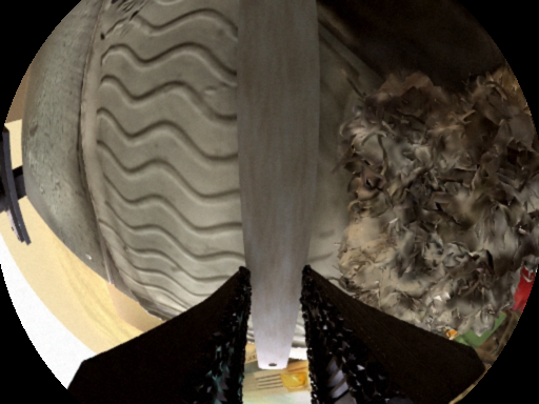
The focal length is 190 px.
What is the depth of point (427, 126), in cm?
4.1
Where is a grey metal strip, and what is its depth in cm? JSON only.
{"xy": [280, 66], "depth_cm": 5.0}
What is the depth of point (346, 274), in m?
0.070
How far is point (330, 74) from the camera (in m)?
0.062
